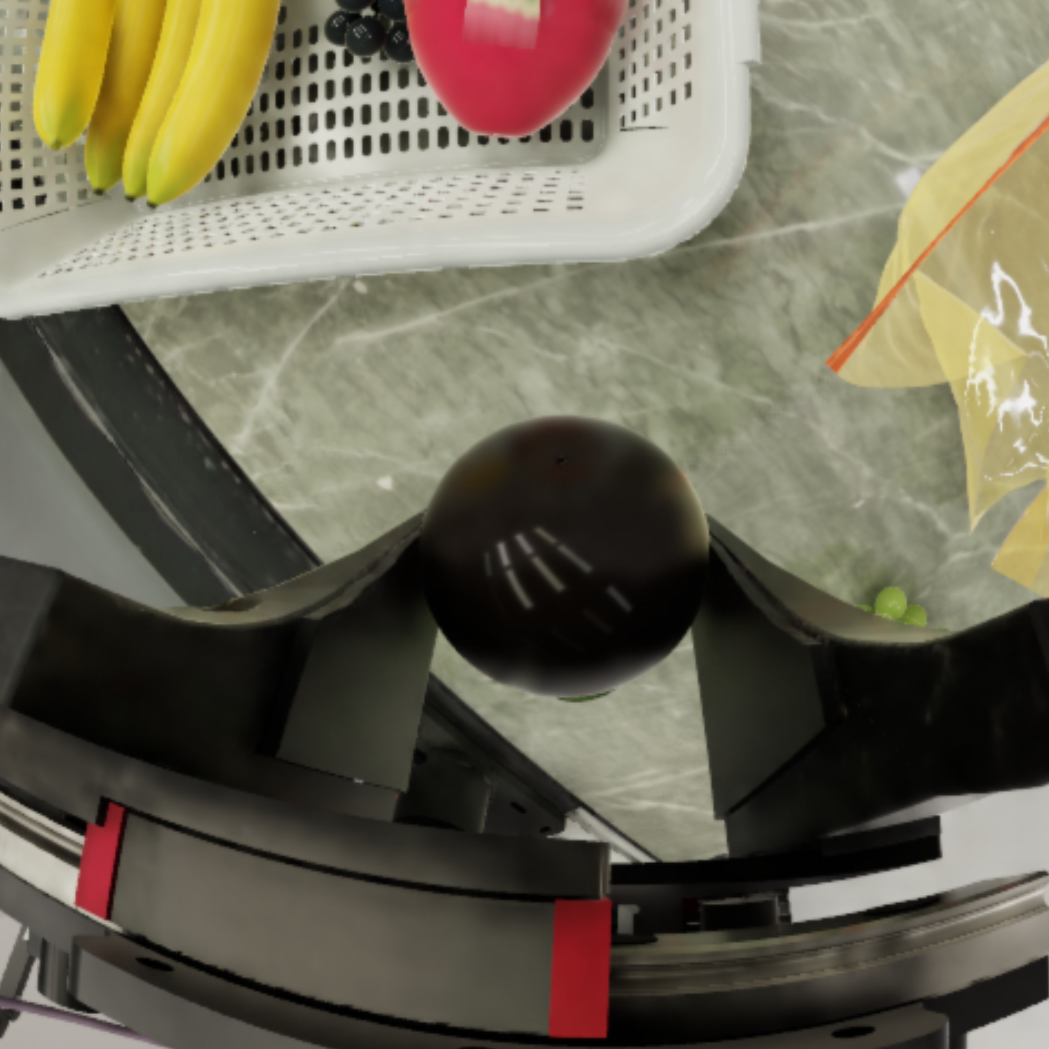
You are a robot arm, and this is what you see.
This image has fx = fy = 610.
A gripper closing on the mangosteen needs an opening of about 55 millimetres.
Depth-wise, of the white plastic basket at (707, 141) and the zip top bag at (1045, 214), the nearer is the white plastic basket.
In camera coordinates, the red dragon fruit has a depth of 167 millimetres.
